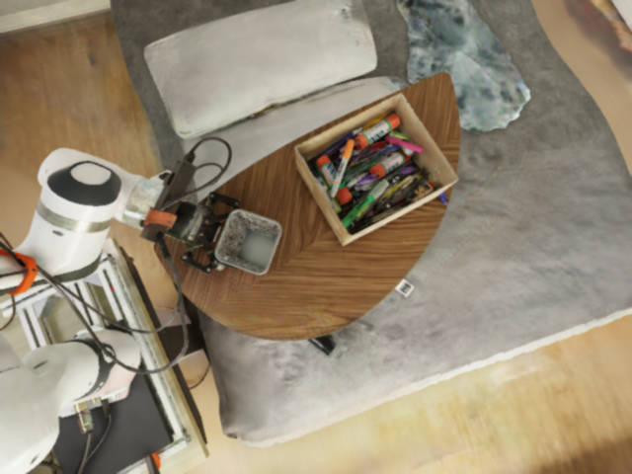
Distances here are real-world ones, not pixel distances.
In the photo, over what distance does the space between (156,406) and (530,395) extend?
1566 millimetres

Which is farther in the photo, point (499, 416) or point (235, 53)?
point (499, 416)

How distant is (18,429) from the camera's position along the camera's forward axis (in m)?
0.47

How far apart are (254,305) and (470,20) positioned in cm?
136.0

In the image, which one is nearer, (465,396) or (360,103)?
(360,103)

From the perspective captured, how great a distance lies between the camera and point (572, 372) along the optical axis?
1.61 m

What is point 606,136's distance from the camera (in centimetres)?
133.4

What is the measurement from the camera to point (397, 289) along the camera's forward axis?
1185mm

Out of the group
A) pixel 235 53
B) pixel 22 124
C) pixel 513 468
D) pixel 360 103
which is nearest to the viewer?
pixel 235 53

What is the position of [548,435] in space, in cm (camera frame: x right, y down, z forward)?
(101.8, 87.1, 155.0)

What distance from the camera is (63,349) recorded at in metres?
0.64

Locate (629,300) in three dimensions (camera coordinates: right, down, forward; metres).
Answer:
(1.121, 0.228, 1.265)

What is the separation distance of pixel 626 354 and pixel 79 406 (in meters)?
2.13

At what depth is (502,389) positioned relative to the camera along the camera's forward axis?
1.59 metres

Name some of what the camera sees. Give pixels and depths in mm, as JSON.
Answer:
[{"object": "glue stick", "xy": [329, 171], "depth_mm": 689}, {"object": "light grey cushion", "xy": [254, 45], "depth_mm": 1054}]

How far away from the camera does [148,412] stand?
81.1 cm

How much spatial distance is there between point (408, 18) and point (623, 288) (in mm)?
1276

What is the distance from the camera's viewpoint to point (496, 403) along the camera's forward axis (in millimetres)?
1574
